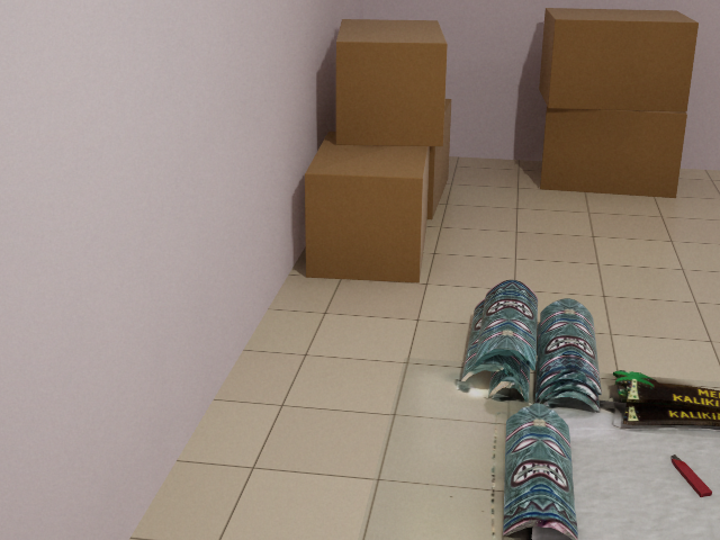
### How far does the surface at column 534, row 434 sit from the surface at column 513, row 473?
0.13 metres.

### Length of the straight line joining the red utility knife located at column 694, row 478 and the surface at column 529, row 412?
0.42 metres.

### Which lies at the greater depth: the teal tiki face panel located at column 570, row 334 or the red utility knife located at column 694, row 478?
The teal tiki face panel.

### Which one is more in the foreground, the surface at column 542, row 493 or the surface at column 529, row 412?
The surface at column 542, row 493.

